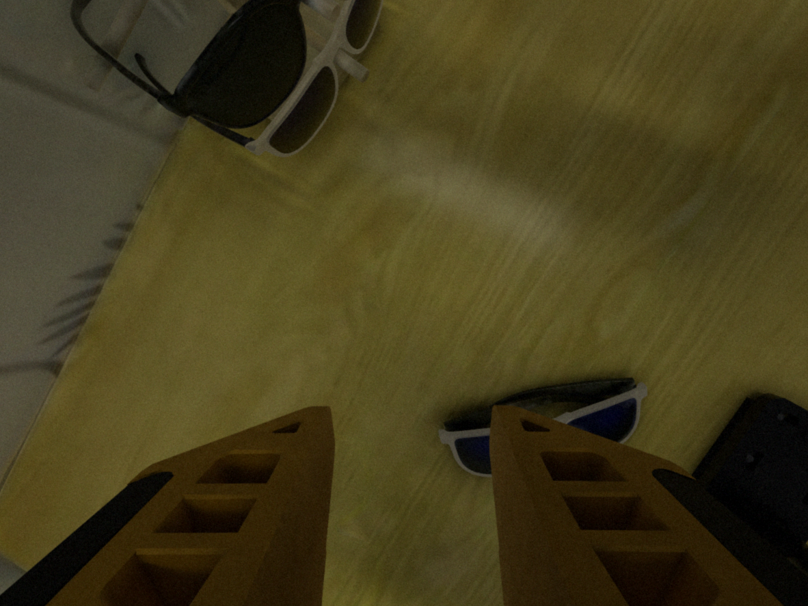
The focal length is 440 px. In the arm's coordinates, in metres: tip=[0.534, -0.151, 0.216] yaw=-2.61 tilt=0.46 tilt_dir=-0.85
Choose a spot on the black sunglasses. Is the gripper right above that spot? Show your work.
Black sunglasses: at (225, 71)
Spot straight below the gripper: (441, 305)
Gap right in the picture ≈ -0.084 m
Gap up in the picture ≈ 0.112 m
Picture right, in the arm's axes = (cos(yaw), sin(yaw)) = (cos(-2.61), sin(-2.61)) = (-0.862, -0.507)
Picture up, in the arm's axes = (-sin(yaw), cos(yaw)) = (0.507, -0.862)
Move = gap right × picture right + gap up × picture up = -0.084 × (-0.862, -0.507) + 0.112 × (0.507, -0.862) = (0.129, -0.054) m
Goal = tip + move = (0.534, -0.151) + (0.129, -0.054) = (0.663, -0.205) m
Length of the move = √(0.129² + (-0.054)²) = 0.140 m
Lined up (within 0.02 m)? 0.140 ≥ 0.02, so no
